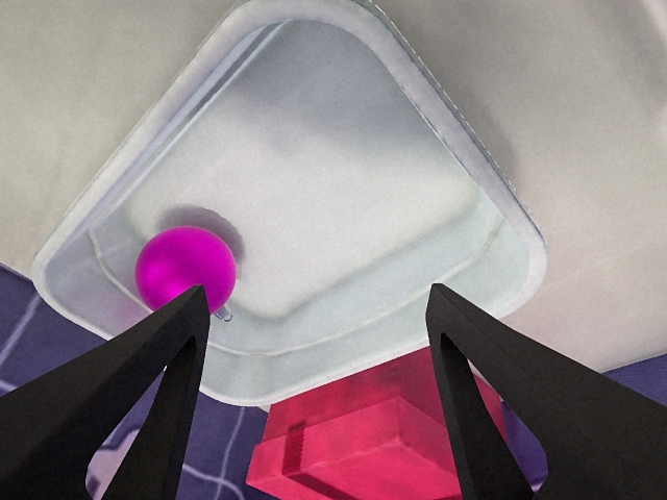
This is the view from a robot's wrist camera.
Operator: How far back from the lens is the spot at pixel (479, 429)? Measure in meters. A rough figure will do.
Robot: 0.10 meters
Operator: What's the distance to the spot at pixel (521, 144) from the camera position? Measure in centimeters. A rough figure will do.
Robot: 20 centimeters
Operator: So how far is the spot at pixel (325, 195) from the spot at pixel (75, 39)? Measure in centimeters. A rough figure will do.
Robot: 14 centimeters
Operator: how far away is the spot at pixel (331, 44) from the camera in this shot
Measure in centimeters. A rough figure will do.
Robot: 18 centimeters
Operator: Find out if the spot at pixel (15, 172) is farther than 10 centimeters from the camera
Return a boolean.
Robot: True
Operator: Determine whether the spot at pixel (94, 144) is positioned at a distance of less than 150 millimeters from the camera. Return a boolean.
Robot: False
